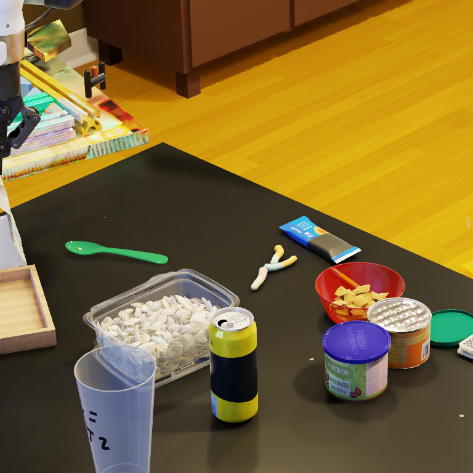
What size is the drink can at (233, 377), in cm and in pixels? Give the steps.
Physical span: about 15.0 cm
Opposite edges: (232, 306), (234, 426)
Apparent span = sqrt((234 - 232)^2 + (426 - 306)^2) = 120 px
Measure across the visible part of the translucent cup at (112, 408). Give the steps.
Physical span: about 8.0 cm
Opposite edges: (82, 408), (153, 408)
Apparent span = 153 - 82 = 71 px
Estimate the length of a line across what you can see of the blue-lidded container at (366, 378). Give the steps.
Physical span: about 7.9 cm
Opposite edges: (325, 377), (387, 377)
Apparent span = 387 - 325 = 62 px
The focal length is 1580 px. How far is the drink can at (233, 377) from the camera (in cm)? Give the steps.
Depth = focal length * physical span / apparent span = 1580 * 15.0 / 120 = 197.5 cm
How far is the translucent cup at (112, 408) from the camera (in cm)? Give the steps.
Depth = focal length * physical span / apparent span = 1580 * 8.0 / 71 = 178.0 cm
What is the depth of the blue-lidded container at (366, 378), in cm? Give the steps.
Depth = focal length * physical span / apparent span = 1580 * 7.9 / 62 = 201.3 cm
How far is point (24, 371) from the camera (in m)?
2.087
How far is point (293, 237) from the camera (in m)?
2.367
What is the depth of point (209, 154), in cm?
427.8
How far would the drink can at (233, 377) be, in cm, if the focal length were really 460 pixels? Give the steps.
Depth = focal length * physical span / apparent span = 460 * 15.0 / 120 = 57.5 cm
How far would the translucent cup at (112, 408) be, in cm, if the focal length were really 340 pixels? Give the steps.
Depth = focal length * physical span / apparent span = 340 * 8.0 / 71 = 38.3 cm
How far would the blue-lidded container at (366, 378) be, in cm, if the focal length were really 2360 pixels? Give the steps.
Depth = focal length * physical span / apparent span = 2360 * 7.9 / 62 = 300.7 cm
